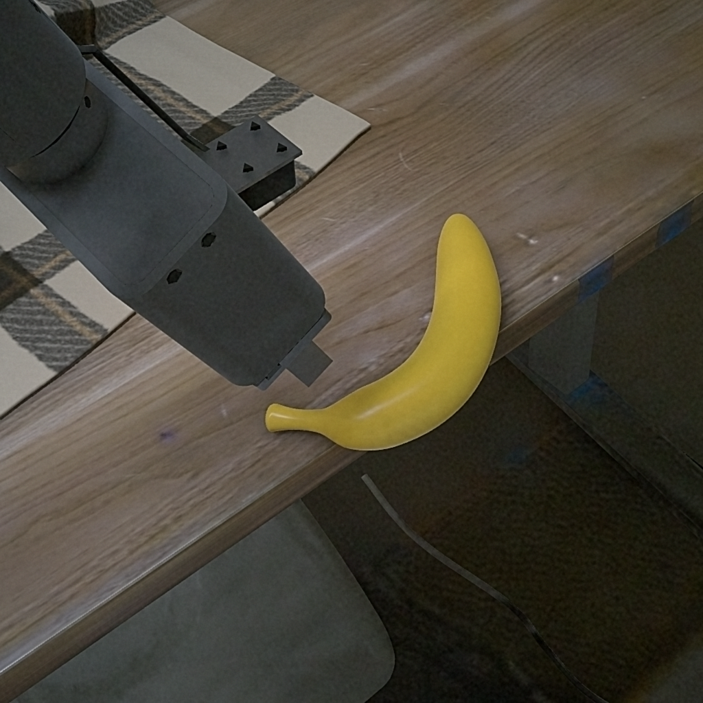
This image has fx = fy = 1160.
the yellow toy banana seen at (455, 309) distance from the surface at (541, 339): 106.4 cm
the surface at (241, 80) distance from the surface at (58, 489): 34.3 cm
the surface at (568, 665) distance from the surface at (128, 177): 121.4 cm
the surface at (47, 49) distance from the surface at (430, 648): 123.9 cm
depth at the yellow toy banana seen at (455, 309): 60.1 cm
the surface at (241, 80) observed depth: 80.2 cm
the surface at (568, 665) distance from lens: 143.1 cm
